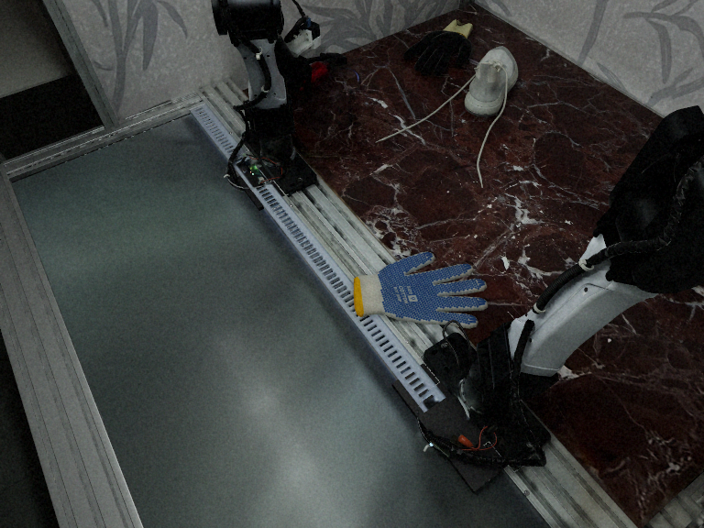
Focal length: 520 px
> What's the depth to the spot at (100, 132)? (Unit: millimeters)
1123
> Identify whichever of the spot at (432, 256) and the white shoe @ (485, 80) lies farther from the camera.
white shoe @ (485, 80)
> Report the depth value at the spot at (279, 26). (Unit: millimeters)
722
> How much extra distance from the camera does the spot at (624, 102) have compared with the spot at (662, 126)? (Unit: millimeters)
745
